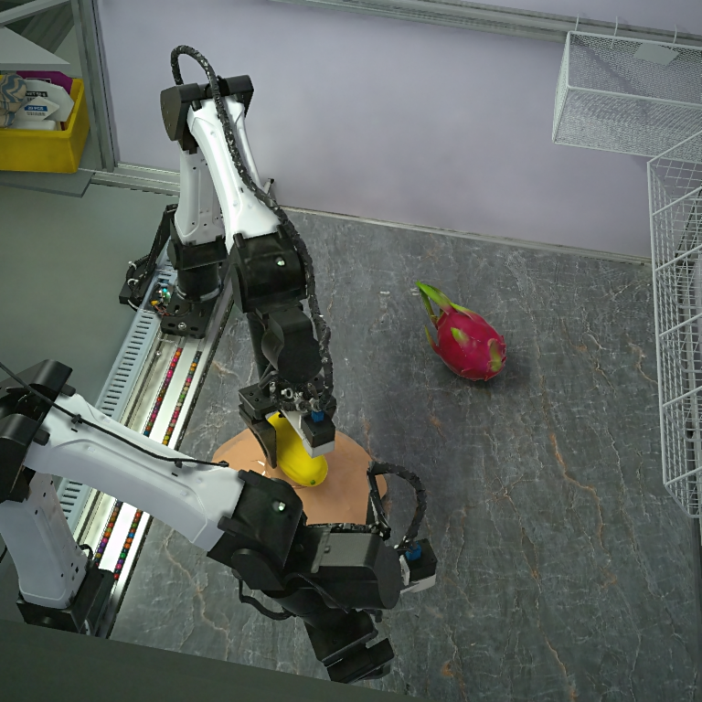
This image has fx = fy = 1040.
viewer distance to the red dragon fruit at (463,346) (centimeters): 151
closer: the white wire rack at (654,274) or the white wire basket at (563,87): white wire rack
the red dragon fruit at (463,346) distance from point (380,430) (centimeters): 17
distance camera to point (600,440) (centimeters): 149
